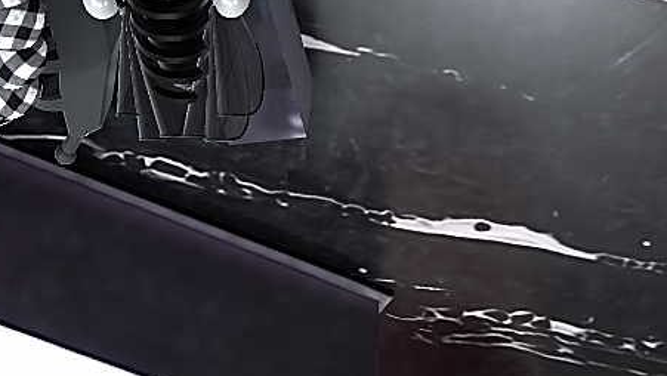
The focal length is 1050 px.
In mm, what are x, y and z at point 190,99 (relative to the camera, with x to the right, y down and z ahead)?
(-31, -19, 221)

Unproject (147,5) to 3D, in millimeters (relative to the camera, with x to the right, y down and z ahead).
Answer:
(-37, -37, 206)

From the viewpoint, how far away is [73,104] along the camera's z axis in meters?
0.27

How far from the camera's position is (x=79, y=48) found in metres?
0.26

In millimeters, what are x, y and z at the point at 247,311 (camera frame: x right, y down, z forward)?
(-25, 35, 303)

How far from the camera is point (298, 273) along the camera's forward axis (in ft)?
1.06

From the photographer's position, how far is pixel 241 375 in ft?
0.94

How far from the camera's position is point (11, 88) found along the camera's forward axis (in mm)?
232

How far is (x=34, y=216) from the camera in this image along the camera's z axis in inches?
11.40

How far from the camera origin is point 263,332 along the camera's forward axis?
30.1 centimetres

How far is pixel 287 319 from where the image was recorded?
0.31 metres

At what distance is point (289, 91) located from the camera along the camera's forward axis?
9.87 inches

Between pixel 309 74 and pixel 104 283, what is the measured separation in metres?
0.08
